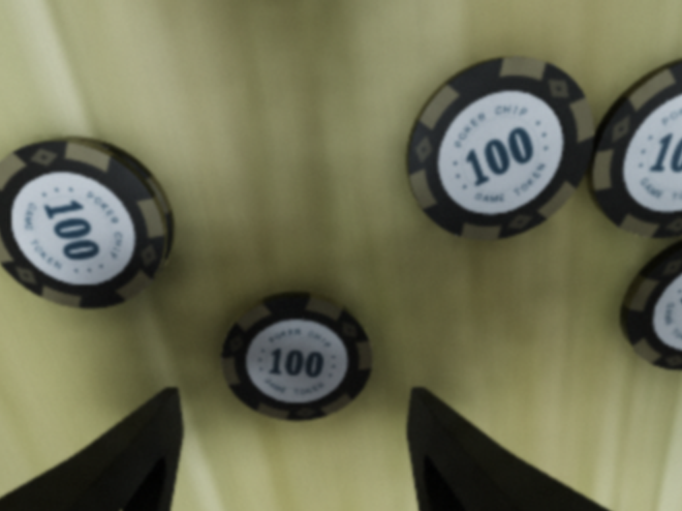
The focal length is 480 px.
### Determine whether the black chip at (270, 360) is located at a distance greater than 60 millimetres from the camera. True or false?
True.

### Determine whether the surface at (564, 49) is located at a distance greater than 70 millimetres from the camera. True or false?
True.

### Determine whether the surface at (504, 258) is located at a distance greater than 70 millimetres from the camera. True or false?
True.

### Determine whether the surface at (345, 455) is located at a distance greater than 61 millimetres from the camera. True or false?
True.

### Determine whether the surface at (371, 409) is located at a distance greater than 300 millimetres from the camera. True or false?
False.

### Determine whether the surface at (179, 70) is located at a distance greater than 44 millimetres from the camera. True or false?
True.

